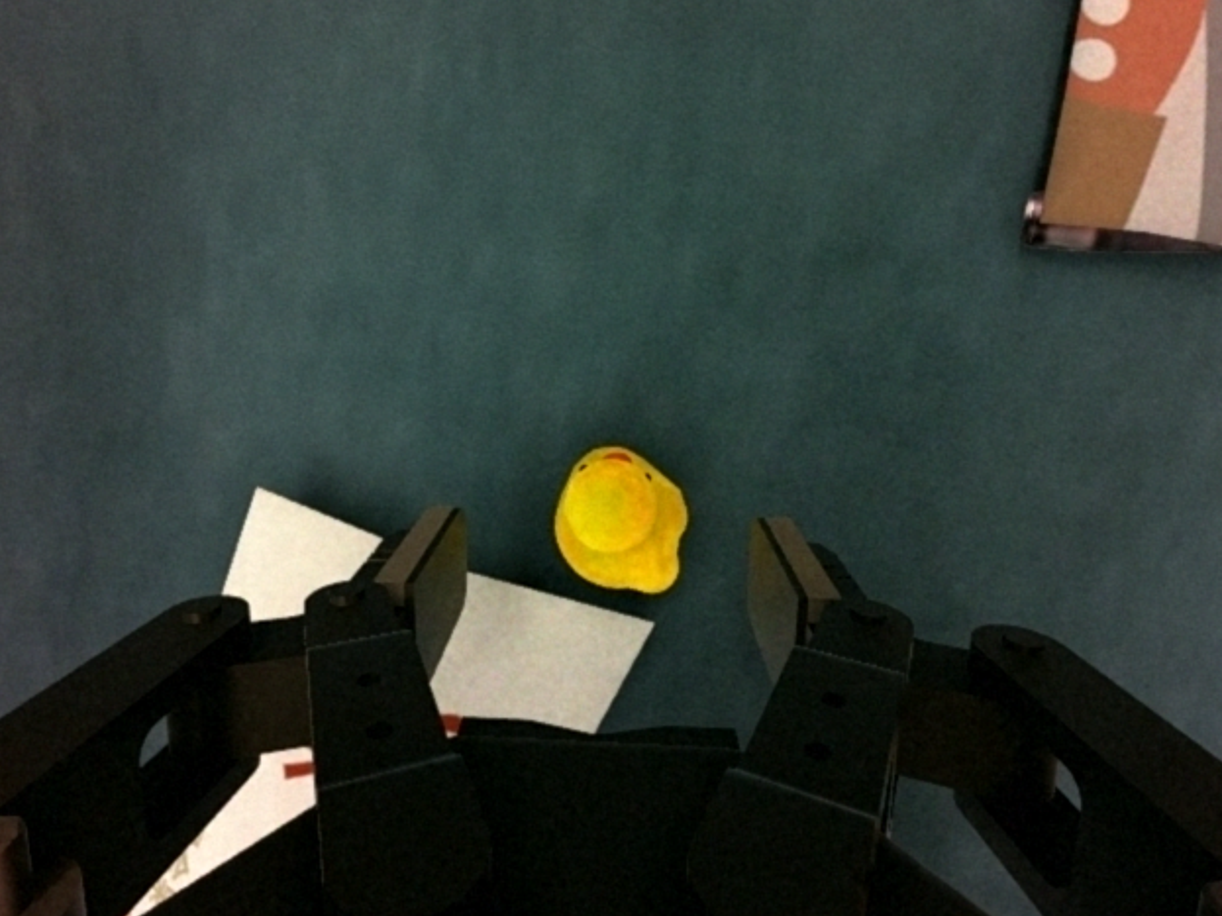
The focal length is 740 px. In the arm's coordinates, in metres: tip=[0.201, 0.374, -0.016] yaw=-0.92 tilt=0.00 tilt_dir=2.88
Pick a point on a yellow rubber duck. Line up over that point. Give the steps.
Yellow rubber duck: pixel (603, 534)
Going straight down, the gripper lands at: (608, 515)
Error right in the picture ≈ -0.001 m
Error up in the picture ≈ -0.005 m
Picture right, in the arm's axes = (cos(yaw), sin(yaw)) = (cos(-0.92), sin(-0.92)) = (0.606, -0.796)
Picture up, in the arm's axes = (-sin(yaw), cos(yaw)) = (0.796, 0.606)
Move = error right × picture right + error up × picture up = -0.001 × (0.606, -0.796) + (-0.005) × (0.796, 0.606) = (-0.005, -0.002) m
Target = tip + move = (0.201, 0.374) + (-0.005, -0.002) = (0.196, 0.372) m
Length of the move = √((-0.005)² + (-0.002)²) = 0.005 m
Lined up before moving (within 0.02 m)? 0.005 < 0.02, so yes
